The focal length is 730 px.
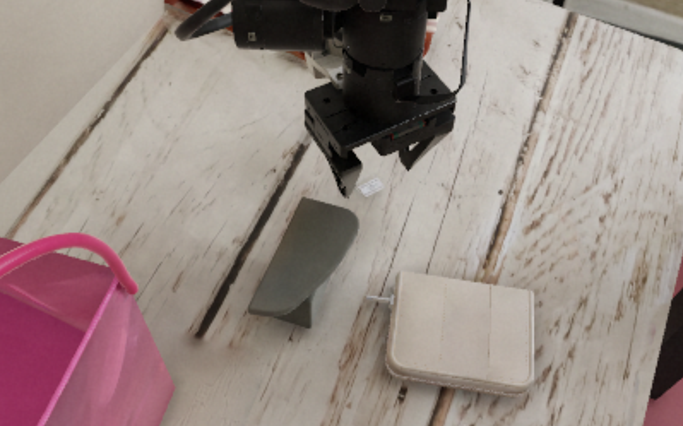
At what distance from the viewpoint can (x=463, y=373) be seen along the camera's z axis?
558 millimetres

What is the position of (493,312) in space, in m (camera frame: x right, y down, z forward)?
(0.122, 0.079, 0.587)

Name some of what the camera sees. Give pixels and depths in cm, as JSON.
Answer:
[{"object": "beige zip wallet", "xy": [452, 339], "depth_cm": 57.2}]

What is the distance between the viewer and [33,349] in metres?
0.582

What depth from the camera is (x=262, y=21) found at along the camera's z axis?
0.464 m

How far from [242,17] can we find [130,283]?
182 mm

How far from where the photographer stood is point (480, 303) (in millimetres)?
593

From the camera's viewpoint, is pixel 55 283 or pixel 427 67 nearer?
pixel 55 283

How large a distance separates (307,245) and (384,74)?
153mm

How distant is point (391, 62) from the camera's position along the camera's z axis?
1.592ft

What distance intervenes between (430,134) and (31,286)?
0.309 metres

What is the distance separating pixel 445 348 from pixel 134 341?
0.786 ft

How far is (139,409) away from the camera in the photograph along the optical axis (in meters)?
0.499

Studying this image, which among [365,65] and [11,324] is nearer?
[365,65]

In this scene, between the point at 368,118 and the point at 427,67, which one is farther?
the point at 427,67

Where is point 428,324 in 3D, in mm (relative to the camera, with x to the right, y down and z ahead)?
(69, 88, 579)

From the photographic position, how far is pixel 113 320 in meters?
0.416

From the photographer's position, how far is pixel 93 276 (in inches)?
16.83
